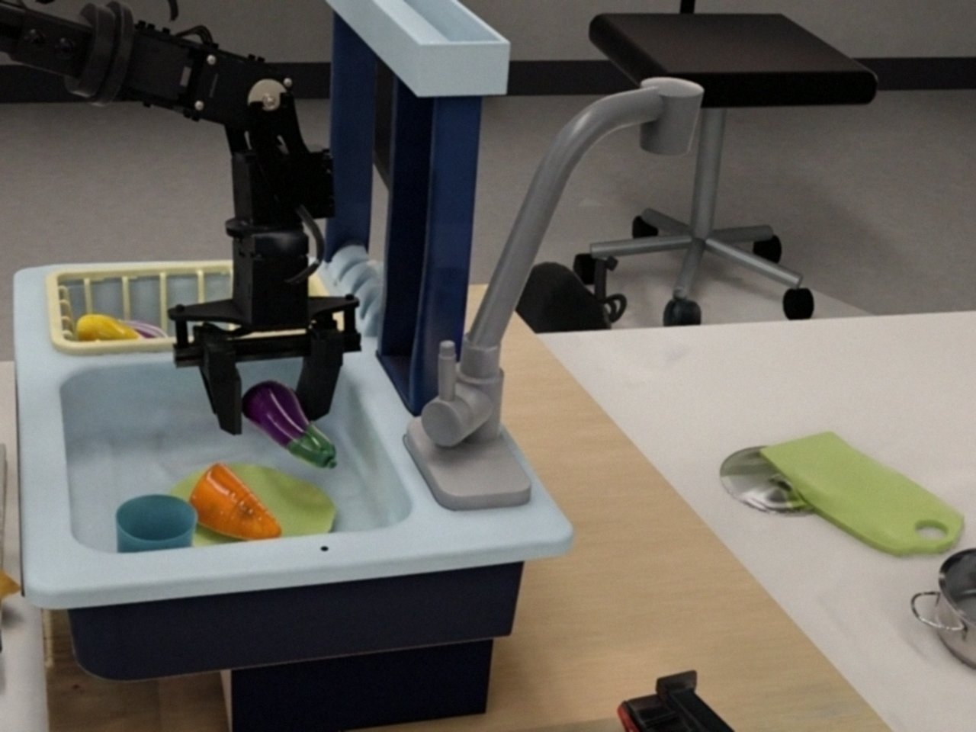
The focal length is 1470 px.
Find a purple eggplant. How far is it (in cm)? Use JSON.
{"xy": [281, 418], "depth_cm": 75.4}
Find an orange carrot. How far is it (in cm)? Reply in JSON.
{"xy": [242, 509], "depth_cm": 72.8}
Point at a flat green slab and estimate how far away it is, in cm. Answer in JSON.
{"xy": [836, 478], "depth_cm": 101.2}
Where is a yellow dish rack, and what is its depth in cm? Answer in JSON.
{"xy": [200, 268], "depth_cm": 91.0}
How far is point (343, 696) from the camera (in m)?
0.741
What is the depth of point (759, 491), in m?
1.001
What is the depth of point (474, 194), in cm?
71.8
